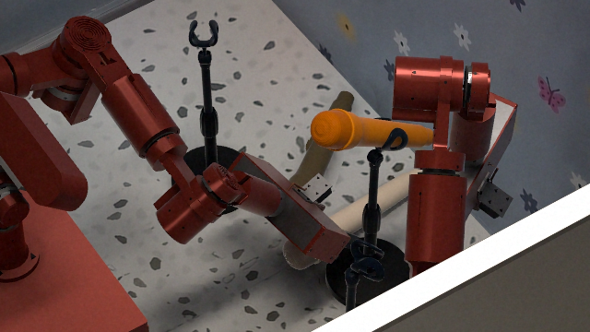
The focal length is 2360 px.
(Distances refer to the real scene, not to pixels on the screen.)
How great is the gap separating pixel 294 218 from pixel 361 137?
0.600 ft

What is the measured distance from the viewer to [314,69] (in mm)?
3338

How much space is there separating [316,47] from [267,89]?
107 millimetres

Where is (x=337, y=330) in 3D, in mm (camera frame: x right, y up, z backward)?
(35, -135, -1940)

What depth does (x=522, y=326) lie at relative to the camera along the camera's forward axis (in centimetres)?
209.3

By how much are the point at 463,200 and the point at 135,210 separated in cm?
87.5

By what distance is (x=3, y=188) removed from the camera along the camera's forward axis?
238.8cm

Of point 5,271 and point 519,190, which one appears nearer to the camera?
point 5,271

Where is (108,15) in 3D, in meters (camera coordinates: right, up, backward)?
(-0.276, 0.223, -3.495)

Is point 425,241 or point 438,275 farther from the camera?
point 425,241

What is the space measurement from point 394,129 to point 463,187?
0.497 meters

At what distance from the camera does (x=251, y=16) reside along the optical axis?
3.400m

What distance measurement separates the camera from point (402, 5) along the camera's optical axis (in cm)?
309.6

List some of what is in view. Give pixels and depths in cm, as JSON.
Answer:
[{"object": "orange microphone", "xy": [358, 129], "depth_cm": 280.8}, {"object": "black stand", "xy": [206, 157], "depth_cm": 316.0}]

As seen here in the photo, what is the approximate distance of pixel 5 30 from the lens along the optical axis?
133.19 inches

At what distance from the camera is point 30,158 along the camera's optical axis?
2.362 meters

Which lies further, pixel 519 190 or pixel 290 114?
pixel 290 114

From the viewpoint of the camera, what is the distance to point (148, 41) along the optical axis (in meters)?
3.367
